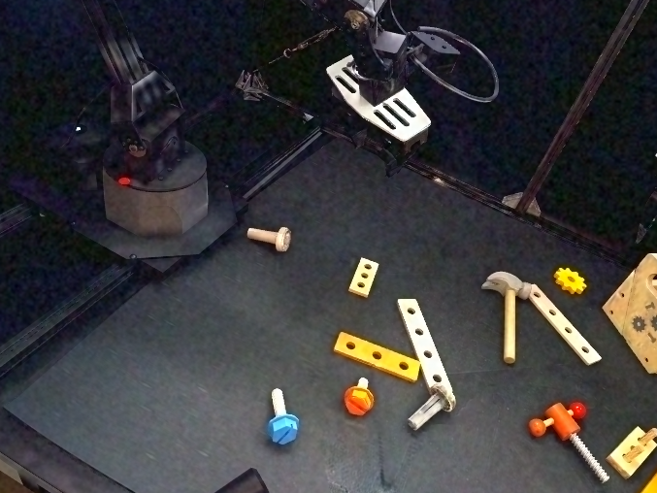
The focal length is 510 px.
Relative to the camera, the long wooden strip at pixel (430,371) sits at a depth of 25 in.
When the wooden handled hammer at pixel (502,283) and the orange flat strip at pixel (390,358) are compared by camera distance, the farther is the wooden handled hammer.
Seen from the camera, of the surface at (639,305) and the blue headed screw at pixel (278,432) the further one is the surface at (639,305).
